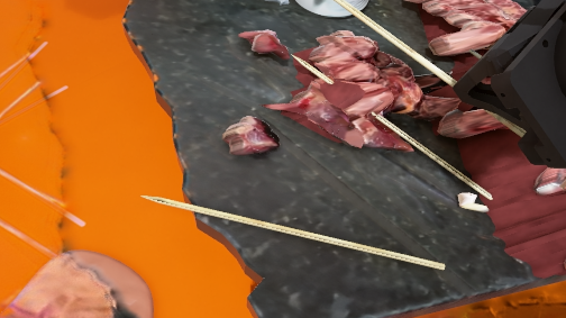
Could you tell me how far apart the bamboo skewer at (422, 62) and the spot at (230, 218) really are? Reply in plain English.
The bamboo skewer at (422, 62) and the spot at (230, 218) are 7.4 inches apart.

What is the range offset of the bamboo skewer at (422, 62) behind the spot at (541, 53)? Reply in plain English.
Compared with the spot at (541, 53), the bamboo skewer at (422, 62) is farther from the lens by 4.5 inches.

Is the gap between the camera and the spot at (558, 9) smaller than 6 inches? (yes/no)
no

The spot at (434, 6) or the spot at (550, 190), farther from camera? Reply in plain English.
Of the pair the spot at (434, 6) and the spot at (550, 190), the one farther out is the spot at (434, 6).

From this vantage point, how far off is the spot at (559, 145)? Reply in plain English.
From the lens, the spot at (559, 145) is about 9.2 inches away.

